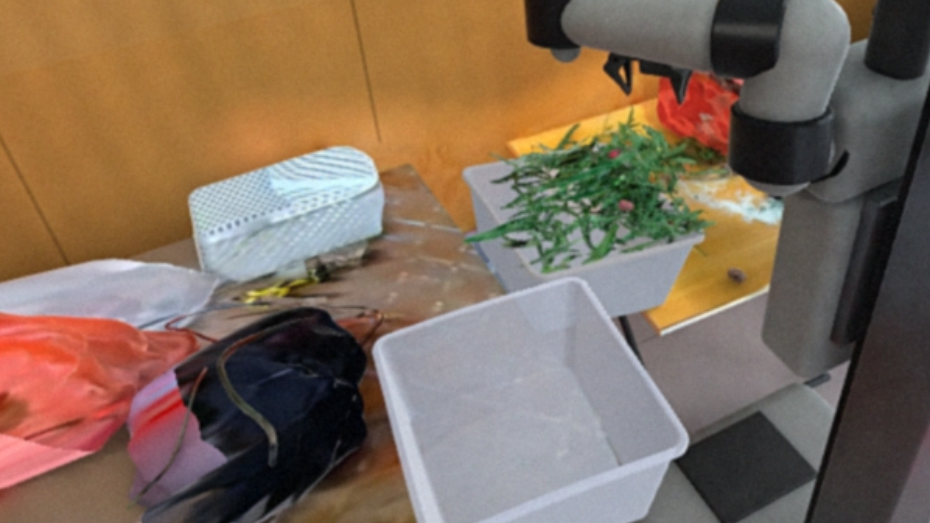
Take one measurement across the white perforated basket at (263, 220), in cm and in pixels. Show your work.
True size ≈ 31.3 cm
Opposite edges: (196, 243), (380, 182)
Size in pixels = √((380 - 196)² + (243 - 182)²) = 194 px
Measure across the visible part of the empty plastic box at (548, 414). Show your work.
True size ≈ 30.2 cm
Opposite edges: (401, 466), (651, 379)
Size in pixels = √((651 - 401)² + (466 - 379)²) = 265 px
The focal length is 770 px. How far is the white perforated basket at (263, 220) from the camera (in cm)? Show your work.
Depth = focal length · true size / size in pixels = 770 · 31.3 / 194 = 124.2 cm
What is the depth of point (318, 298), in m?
1.25
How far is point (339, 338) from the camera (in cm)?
109.4
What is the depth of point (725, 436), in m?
1.38
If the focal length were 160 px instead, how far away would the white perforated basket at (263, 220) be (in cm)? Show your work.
Depth = focal length · true size / size in pixels = 160 · 31.3 / 194 = 25.8 cm
